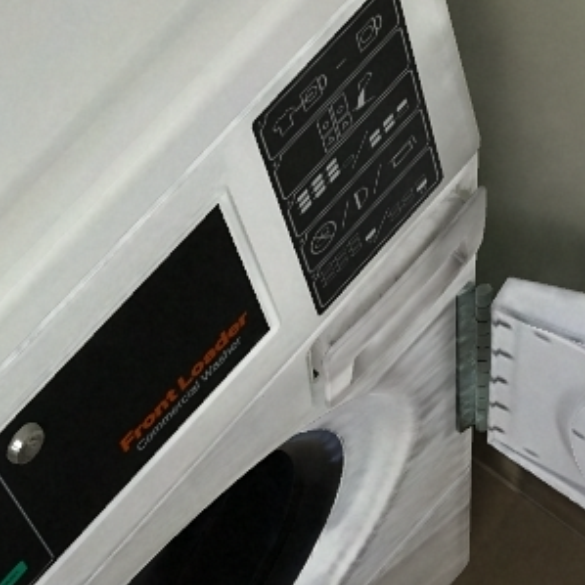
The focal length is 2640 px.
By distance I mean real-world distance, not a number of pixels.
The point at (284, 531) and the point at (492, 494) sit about 0.5 m from each other.
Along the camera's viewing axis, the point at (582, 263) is 1.8 m out.
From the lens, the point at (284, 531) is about 1.8 m away.
